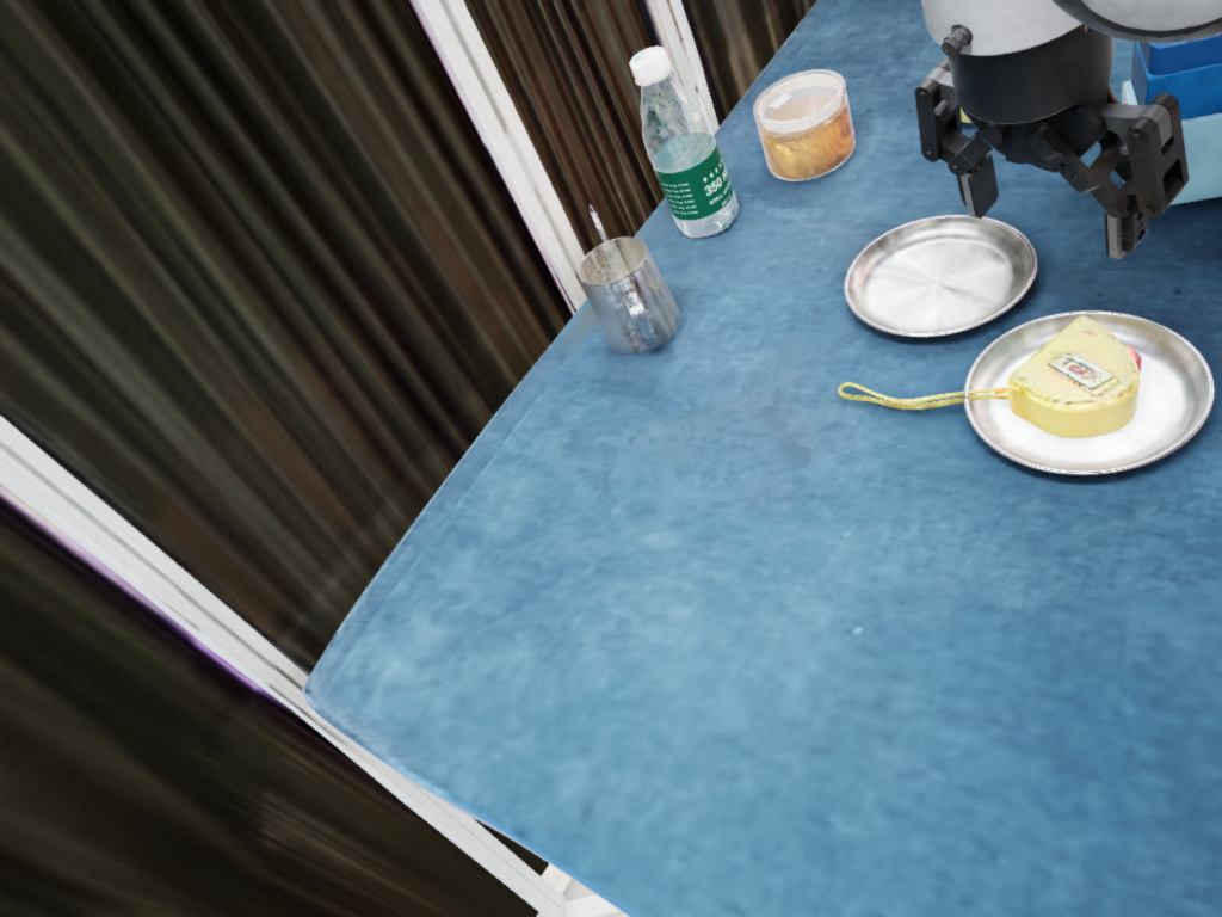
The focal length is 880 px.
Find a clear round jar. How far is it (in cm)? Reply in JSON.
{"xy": [791, 161], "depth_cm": 82.0}
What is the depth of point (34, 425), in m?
0.553
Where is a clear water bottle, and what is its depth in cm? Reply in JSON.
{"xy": [680, 160], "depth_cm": 76.9}
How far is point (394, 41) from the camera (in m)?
0.708
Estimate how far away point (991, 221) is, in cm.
68.8
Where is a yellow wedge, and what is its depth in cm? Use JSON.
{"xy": [1063, 394], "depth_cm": 53.5}
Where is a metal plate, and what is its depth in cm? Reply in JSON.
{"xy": [912, 288], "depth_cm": 68.8}
